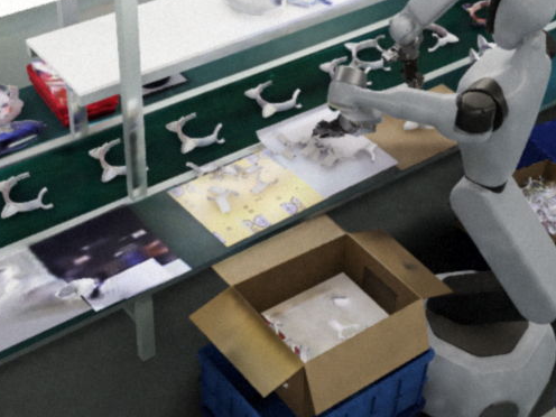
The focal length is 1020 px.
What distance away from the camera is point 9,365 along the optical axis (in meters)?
3.524

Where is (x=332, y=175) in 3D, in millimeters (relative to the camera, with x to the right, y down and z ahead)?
(172, -105, 3236)

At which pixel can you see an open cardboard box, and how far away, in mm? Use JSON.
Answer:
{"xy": [374, 284], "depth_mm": 3042}

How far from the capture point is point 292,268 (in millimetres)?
2996

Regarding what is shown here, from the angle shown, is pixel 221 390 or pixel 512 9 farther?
pixel 221 390

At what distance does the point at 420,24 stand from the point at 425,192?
48.12 inches

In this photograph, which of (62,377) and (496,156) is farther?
(62,377)

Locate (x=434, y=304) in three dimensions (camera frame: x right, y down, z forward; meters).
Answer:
(0.515, 0.316, 3.362)

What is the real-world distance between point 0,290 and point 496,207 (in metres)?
1.419

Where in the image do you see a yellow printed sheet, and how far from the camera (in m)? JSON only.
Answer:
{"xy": [281, 195], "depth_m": 3.151}

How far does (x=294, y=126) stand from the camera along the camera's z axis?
3.410 metres

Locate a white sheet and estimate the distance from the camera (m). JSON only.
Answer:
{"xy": [337, 181], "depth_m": 3.216}

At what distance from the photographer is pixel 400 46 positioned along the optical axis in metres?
3.335

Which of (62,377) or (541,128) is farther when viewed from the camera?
(541,128)

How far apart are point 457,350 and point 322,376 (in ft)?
2.357

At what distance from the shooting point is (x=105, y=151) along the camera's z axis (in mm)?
3274

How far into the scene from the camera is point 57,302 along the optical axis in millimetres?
2771

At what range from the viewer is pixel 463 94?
2676mm

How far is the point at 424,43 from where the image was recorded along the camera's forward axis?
3.884 m

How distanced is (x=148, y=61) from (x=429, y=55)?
1.310 m

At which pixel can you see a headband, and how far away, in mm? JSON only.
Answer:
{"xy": [176, 124], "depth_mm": 3372}
